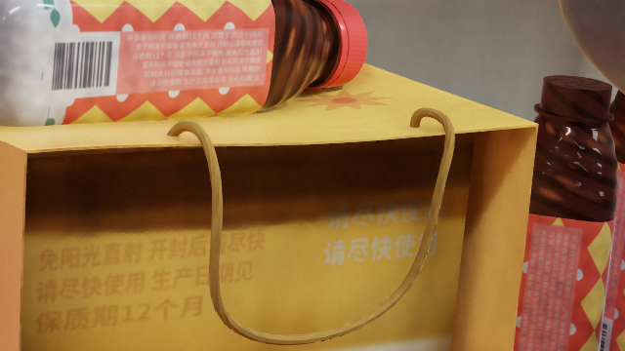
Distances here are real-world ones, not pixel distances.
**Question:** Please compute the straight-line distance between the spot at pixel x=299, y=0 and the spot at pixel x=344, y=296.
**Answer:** Just about 12.8 cm.

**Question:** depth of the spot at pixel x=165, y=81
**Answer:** About 89.5 cm.

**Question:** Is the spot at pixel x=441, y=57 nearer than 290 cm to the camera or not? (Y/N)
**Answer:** Y

